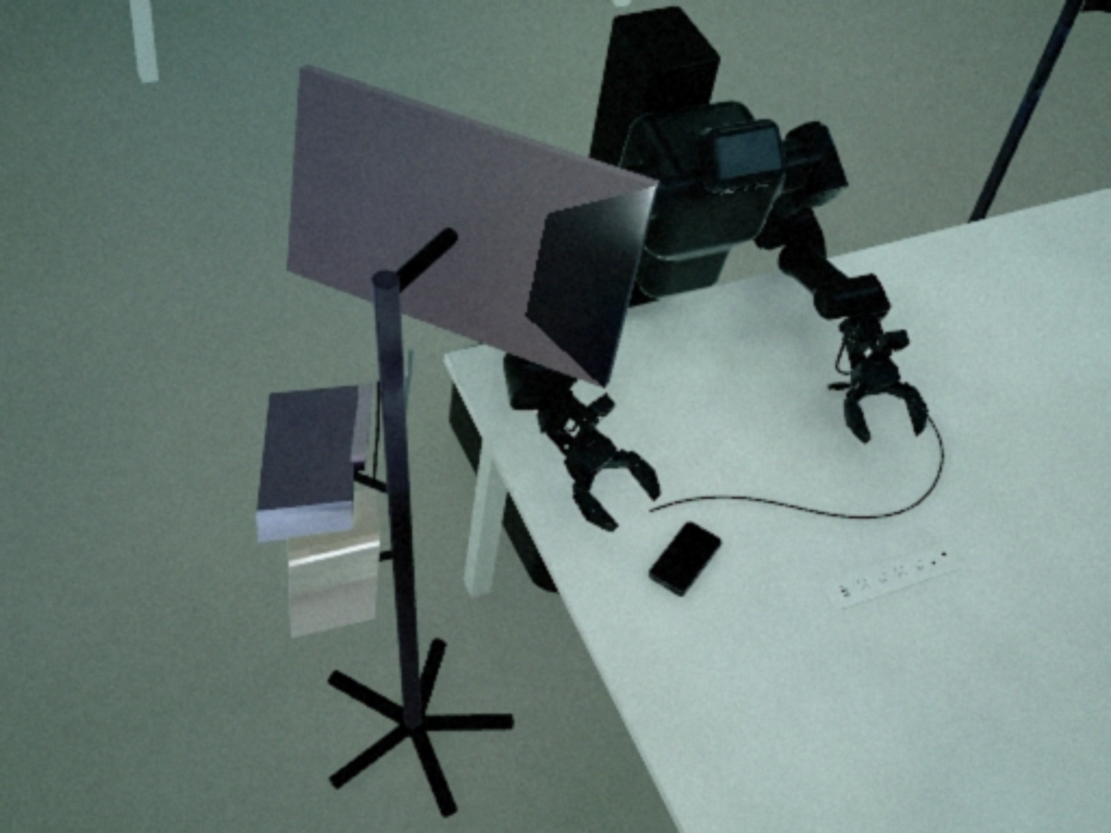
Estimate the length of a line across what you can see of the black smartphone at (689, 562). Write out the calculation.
True size ~ 7.9 cm
Opposite edges: (668, 546), (702, 572)
Size in the image = sqrt((702 - 668)**2 + (572 - 546)**2) = 43 px
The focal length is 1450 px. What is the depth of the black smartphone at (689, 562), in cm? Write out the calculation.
Depth = focal length * true size / size in the image = 1450 * 7.9 / 43 = 266.4 cm
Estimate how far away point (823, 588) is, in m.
2.67
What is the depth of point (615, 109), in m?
2.84
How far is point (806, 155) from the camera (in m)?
2.74
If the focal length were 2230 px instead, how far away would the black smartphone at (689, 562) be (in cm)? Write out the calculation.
Depth = focal length * true size / size in the image = 2230 * 7.9 / 43 = 409.7 cm
